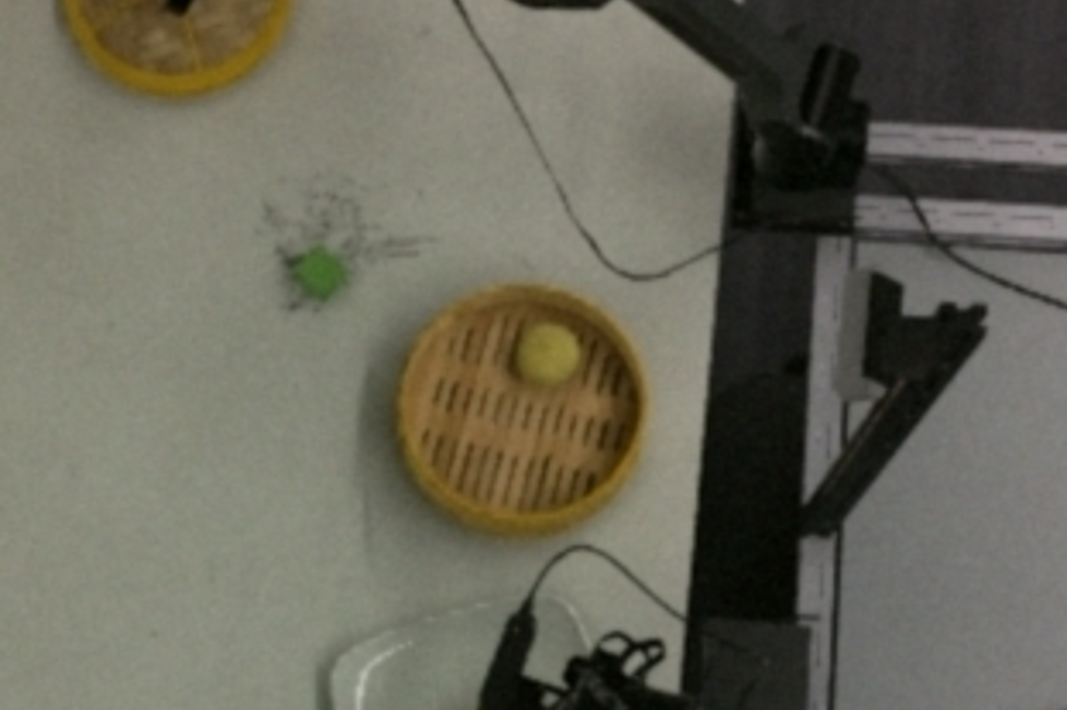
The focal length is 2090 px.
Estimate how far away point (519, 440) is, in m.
1.854
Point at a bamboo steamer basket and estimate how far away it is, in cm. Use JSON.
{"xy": [543, 310], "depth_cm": 187.4}
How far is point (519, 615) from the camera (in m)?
1.690
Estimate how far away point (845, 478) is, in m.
1.676
